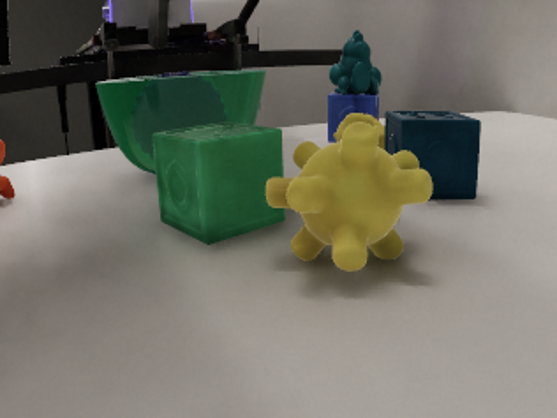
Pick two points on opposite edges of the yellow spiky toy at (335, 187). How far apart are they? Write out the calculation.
True span ≈ 6.9 cm
Opposite edges: (294, 153), (403, 245)
Apparent span = √((403 - 294)² + (245 - 153)²) = 143 px
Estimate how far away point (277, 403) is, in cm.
12.9
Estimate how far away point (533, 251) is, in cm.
22.9
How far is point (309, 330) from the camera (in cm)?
16.7
